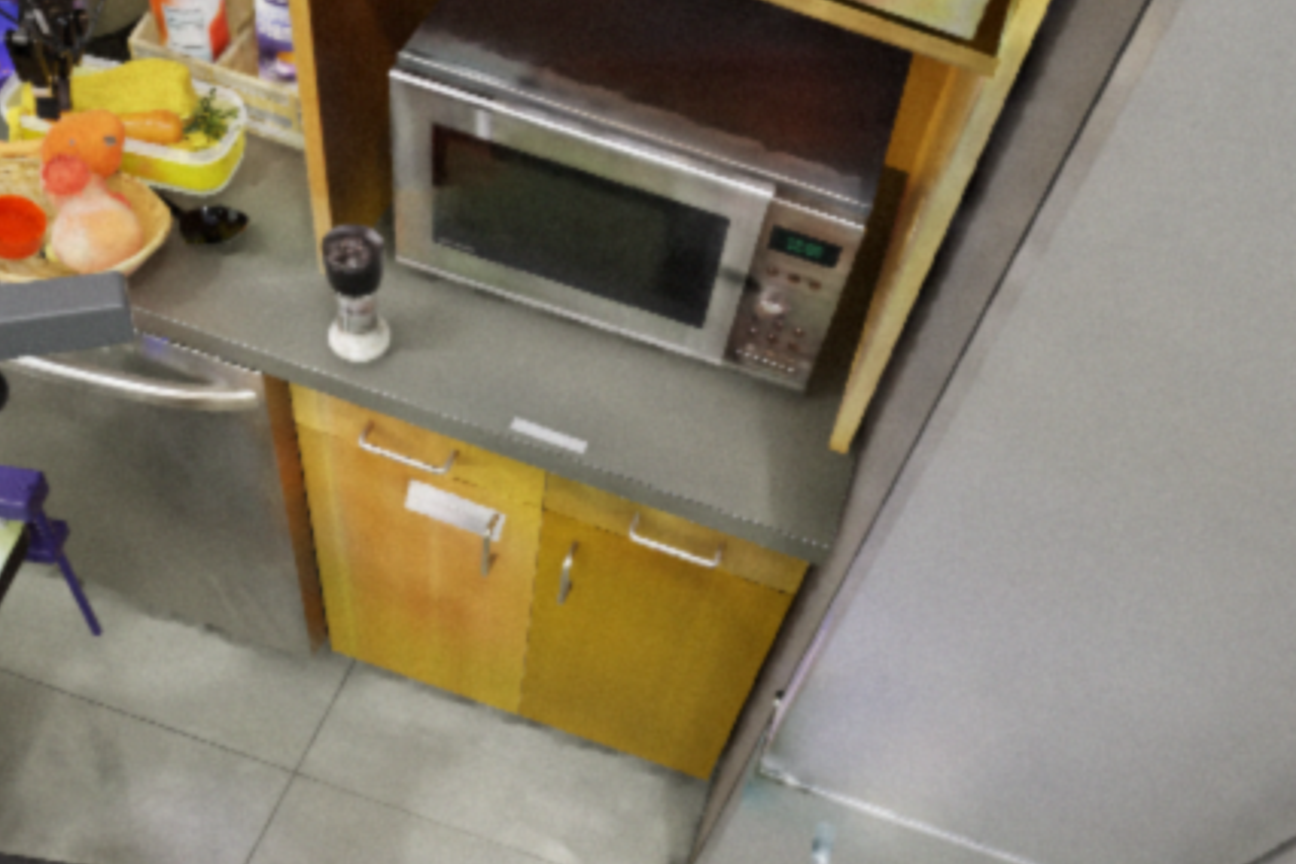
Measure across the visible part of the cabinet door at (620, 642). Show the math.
Actual size ~ 29.7 cm
Edges: (532, 612), (751, 688)
Size in the image = sqrt((751 - 532)**2 + (688 - 612)**2) = 232 px
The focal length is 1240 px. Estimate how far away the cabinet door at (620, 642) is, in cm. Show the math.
Depth = focal length * actual size / size in the image = 1240 * 29.7 / 232 = 158.7 cm
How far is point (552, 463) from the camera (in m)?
1.279
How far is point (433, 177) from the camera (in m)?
1.243
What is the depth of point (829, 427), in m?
1.354
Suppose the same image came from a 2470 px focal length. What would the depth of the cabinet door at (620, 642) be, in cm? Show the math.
Depth = focal length * actual size / size in the image = 2470 * 29.7 / 232 = 316.2 cm
